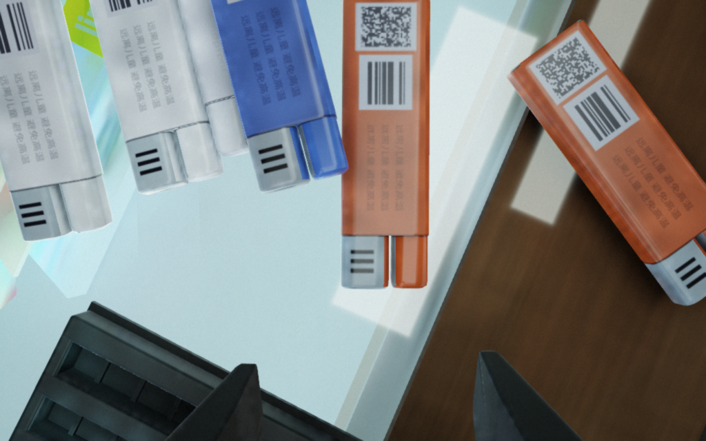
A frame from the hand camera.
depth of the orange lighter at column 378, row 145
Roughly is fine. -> about 18 cm
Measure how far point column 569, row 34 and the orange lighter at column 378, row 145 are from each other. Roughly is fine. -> about 6 cm
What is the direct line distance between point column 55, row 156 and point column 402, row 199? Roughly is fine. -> about 10 cm
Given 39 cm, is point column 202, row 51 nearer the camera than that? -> yep
